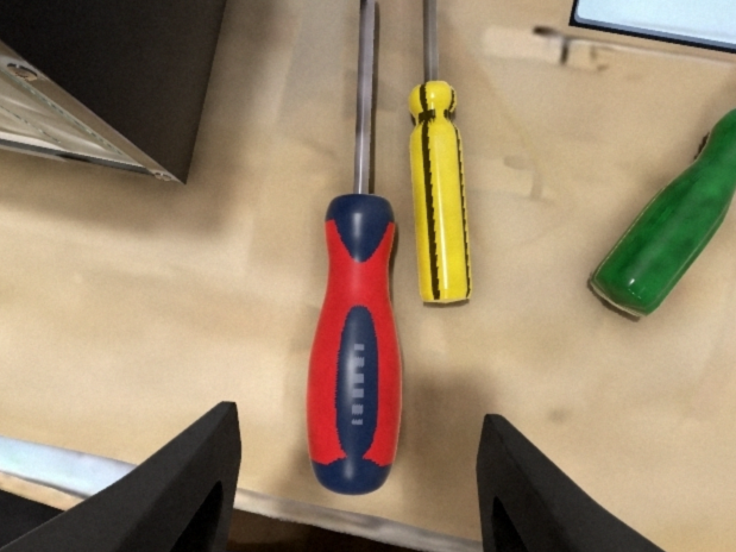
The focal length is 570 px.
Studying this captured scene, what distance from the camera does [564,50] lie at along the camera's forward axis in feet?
0.649

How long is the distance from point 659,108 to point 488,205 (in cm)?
6.3

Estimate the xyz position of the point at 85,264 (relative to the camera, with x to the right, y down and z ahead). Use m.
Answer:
(-0.098, -0.004, 0.191)

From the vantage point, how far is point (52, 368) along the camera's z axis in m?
0.188

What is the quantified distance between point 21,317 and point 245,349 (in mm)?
79

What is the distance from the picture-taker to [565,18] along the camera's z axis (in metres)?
0.199

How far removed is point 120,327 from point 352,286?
84 mm

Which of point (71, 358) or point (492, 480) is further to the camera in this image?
point (71, 358)

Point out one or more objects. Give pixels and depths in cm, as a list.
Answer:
- green screwdriver (686, 212): 17.2 cm

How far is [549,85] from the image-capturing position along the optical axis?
0.197 m

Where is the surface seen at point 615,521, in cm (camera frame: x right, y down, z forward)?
(2.9, 3.0, 6.9)

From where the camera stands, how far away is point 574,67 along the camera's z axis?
0.197m

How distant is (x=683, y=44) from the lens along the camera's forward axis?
0.648ft

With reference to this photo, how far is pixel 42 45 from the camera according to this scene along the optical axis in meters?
0.106

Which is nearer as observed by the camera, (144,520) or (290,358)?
(144,520)

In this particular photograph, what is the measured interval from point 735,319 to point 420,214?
106 millimetres

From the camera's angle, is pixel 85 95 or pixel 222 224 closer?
pixel 85 95

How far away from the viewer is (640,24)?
0.641ft
